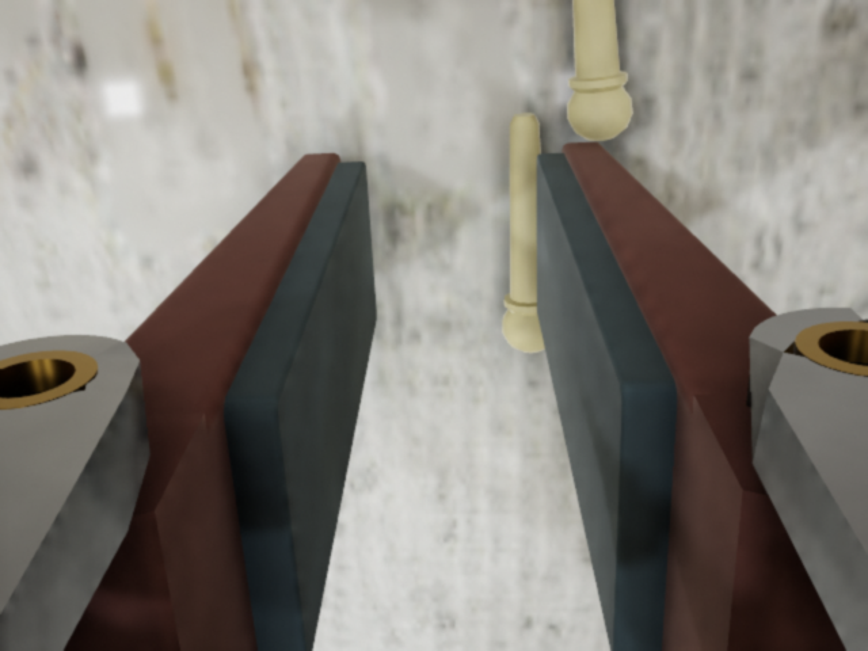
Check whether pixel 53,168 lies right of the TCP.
No
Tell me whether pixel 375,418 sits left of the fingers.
Yes
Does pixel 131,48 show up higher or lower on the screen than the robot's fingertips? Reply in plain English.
In the image, pixel 131,48 appears higher than the robot's fingertips.
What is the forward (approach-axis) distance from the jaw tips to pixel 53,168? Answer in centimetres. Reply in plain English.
Moving straight along its axis, the tool tip reaches the level of pixel 53,168 after 1.1 cm.
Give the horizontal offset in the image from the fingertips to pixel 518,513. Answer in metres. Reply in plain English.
The left/right displacement of pixel 518,513 relative to the tool tip is 0.010 m to the right.
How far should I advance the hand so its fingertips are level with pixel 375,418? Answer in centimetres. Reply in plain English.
The forward offset of pixel 375,418 from the gripper's fingertips along the gripper's pointing direction is 1.4 cm.
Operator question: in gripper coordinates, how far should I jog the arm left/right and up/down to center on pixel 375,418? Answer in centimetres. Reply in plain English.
The alignment correction needed for pixel 375,418 in the gripper's own frame is 1.1 cm to the left and 3.0 cm down.
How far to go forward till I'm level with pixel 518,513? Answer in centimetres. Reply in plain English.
Only counting the approach direction, pixel 518,513 is forward of the fingertip plane by 1.5 cm.
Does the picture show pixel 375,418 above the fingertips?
No.
